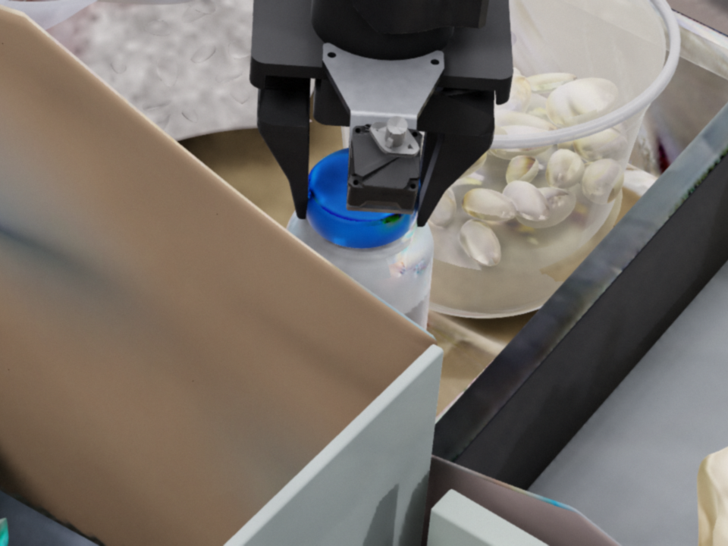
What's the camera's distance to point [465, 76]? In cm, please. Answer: 101.8 cm
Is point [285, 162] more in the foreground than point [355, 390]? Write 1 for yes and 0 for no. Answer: 0
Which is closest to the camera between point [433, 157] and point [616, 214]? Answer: Point [433, 157]
